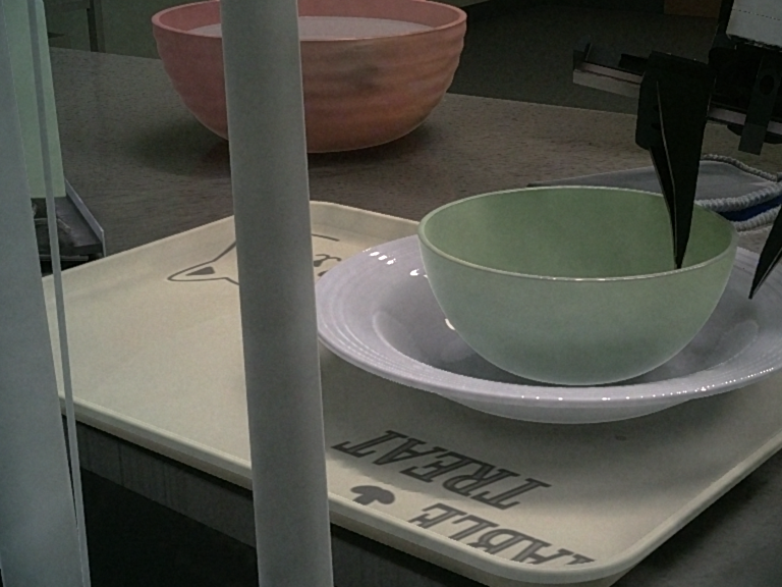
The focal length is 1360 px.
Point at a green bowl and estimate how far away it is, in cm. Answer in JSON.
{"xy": [560, 262], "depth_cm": 64.8}
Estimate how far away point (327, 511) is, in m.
0.416
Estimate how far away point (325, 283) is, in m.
0.606
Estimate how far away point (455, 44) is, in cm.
98.8
